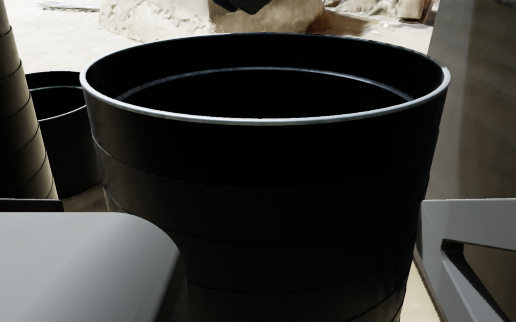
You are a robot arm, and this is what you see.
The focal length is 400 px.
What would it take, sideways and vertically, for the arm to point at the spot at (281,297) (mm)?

12 mm to the right, then 30 mm down

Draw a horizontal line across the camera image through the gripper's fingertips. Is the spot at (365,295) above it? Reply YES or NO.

NO

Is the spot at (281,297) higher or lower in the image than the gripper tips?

lower

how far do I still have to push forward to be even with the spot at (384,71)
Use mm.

~101 mm

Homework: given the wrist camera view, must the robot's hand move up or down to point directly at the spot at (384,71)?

up

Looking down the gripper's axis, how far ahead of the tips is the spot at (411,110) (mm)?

~10 mm

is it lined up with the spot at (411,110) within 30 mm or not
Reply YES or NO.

NO

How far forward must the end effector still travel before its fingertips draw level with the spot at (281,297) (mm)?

~8 mm

